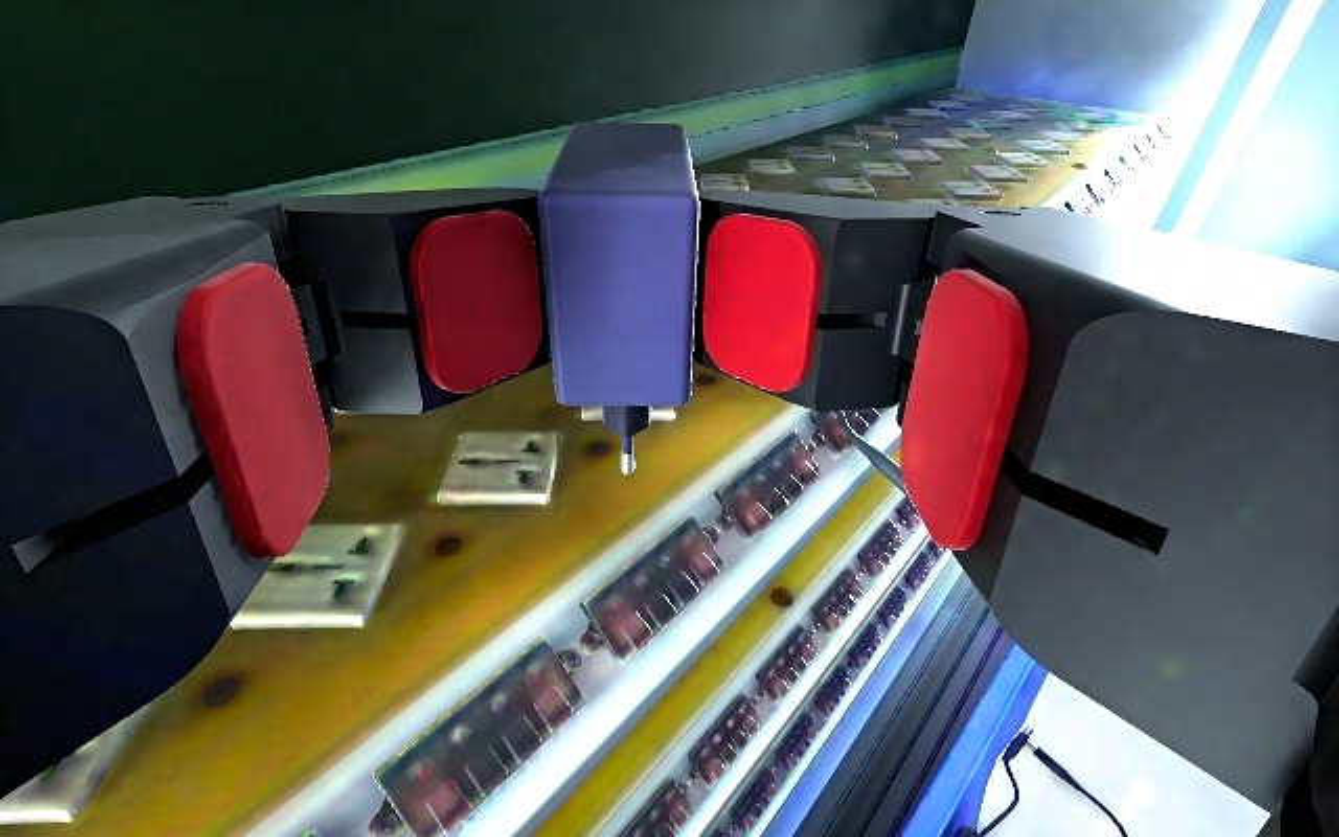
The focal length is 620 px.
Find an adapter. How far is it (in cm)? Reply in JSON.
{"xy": [639, 185], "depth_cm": 12.7}
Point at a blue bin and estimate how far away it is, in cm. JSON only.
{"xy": [946, 796], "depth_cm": 39.3}
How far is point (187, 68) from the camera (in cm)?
31.7
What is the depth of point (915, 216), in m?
0.114
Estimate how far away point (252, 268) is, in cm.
7.5
